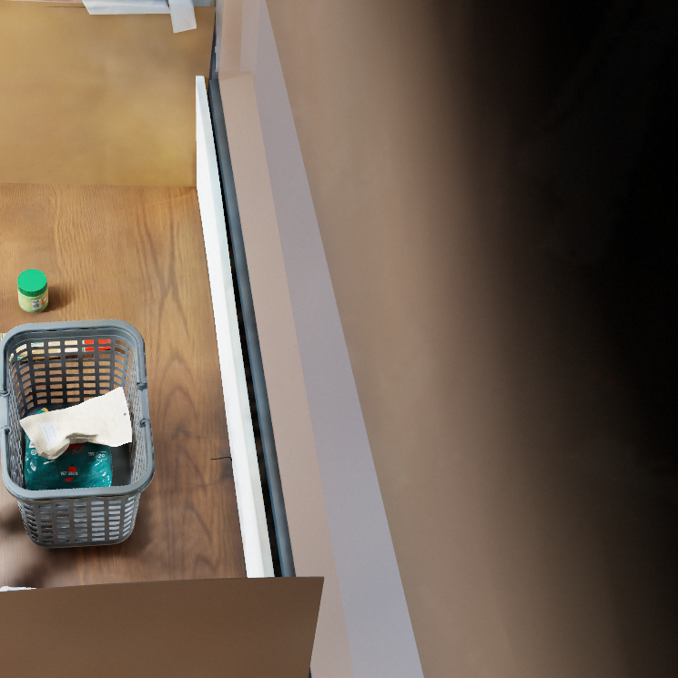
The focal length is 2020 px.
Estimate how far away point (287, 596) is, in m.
3.307
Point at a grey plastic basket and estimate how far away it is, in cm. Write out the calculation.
Pixel: (47, 521)
Opposite edges: (69, 321), (82, 545)
Size in pixels = √((82 - 69)² + (545 - 321)²) = 224 px
Physical size ≈ 46.8 cm
Depth = focal length · physical size / size in pixels = 2020 · 46.8 / 224 = 422.0 cm
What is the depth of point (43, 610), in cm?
327.8
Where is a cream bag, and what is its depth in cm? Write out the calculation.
Pixel: (112, 429)
Opposite edges: (33, 443), (129, 413)
Size in pixels = √((129 - 33)² + (443 - 413)²) = 101 px
Physical size ≈ 20.9 cm
Depth = focal length · physical size / size in pixels = 2020 · 20.9 / 101 = 418.0 cm
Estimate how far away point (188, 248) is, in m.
4.714
